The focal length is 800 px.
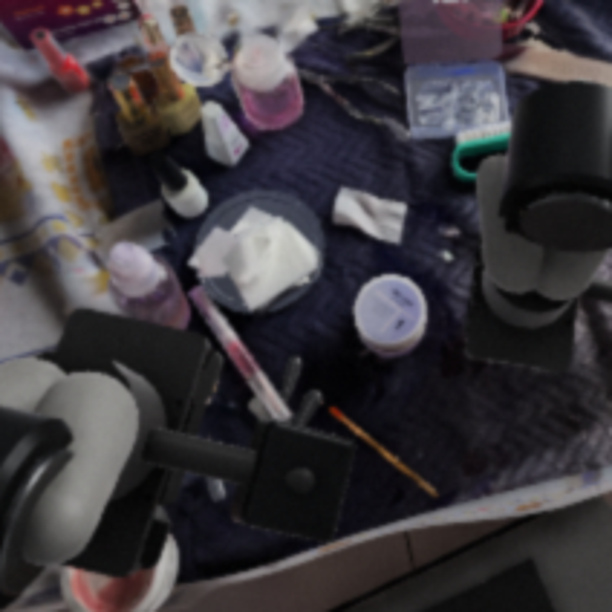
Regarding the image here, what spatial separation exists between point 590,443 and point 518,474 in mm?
57

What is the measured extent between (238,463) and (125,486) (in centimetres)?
4.7

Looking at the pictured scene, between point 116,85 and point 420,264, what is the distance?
10.40 inches

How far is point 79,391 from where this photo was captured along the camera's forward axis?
311mm

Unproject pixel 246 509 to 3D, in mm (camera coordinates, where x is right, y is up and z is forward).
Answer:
(-21, -79, 345)

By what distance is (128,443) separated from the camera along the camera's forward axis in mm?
313

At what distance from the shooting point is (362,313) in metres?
0.575

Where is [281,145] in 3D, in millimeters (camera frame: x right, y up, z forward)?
(-20, 135, 666)

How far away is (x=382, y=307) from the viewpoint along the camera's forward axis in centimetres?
57.4

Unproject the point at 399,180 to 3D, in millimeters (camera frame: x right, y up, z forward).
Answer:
(77, 104, 646)

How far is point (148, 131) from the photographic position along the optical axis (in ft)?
2.118

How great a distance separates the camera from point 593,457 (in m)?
0.574

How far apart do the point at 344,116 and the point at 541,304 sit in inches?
11.48

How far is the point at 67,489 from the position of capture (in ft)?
0.883

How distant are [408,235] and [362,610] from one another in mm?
654

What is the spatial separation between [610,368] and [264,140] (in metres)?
0.333

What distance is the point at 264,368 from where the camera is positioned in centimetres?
62.2

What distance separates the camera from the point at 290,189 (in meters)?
0.656
